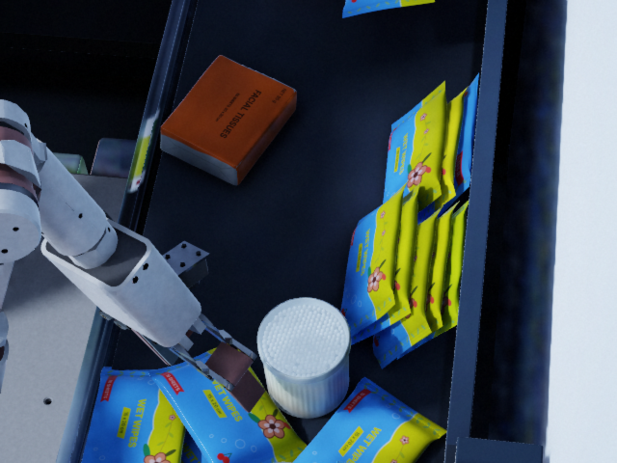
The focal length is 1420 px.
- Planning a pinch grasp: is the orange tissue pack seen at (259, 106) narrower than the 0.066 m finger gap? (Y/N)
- N
